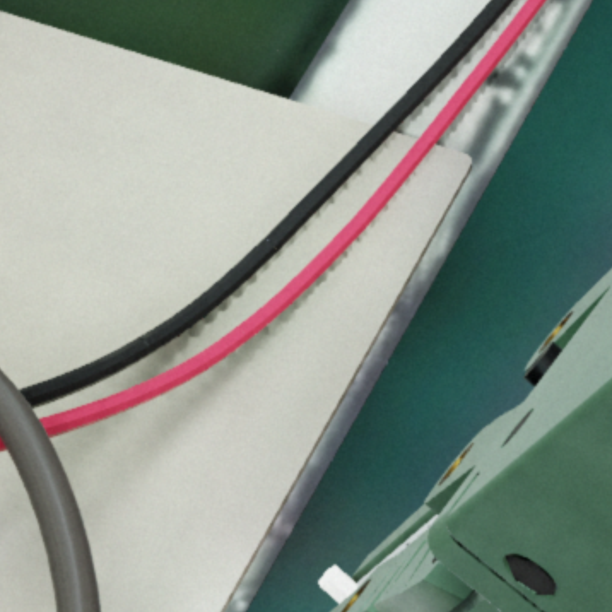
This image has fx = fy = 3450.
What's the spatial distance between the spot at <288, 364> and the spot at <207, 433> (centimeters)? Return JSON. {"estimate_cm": 2.0}
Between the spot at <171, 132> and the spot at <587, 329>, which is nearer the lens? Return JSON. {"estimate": "spot at <587, 329>"}
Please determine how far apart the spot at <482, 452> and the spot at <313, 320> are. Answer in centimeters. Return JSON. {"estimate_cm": 26.4}
